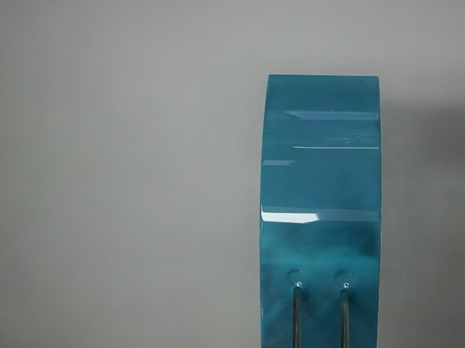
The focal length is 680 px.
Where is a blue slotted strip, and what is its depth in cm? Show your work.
Pixel: (319, 174)
Edges: (259, 218), (381, 218)
Span in the image = 381 - 259 = 122 px
True span: about 2.2 cm
Depth = focal length * true span / span in the image = 680 * 2.2 / 122 = 12.3 cm
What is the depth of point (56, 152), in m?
0.206
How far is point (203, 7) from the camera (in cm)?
19.5
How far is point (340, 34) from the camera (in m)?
0.201
